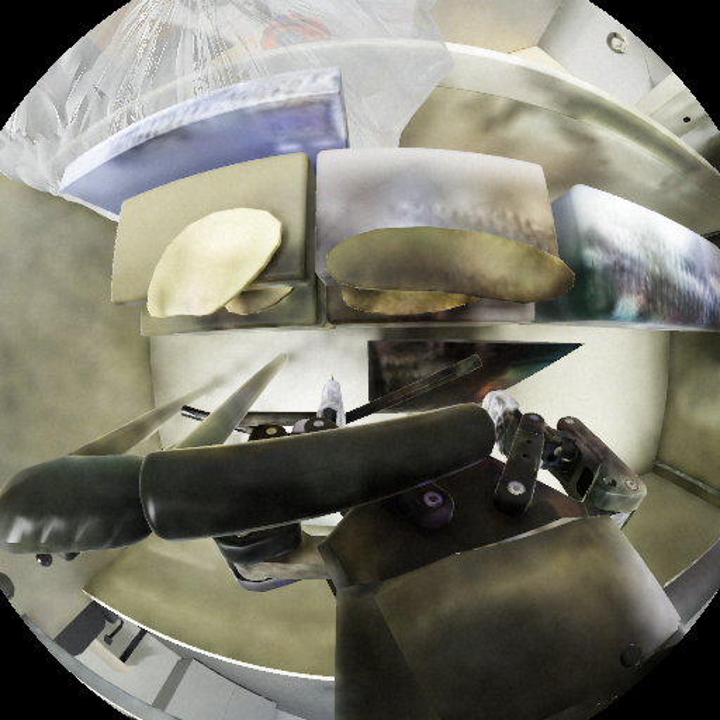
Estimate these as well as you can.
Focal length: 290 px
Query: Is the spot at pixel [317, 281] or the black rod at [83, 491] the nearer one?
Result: The black rod at [83, 491].
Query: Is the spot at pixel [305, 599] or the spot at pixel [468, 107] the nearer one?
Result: The spot at pixel [468, 107].
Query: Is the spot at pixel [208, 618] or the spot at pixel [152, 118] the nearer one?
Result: The spot at pixel [152, 118].
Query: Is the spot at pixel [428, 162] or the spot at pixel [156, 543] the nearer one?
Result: The spot at pixel [428, 162].
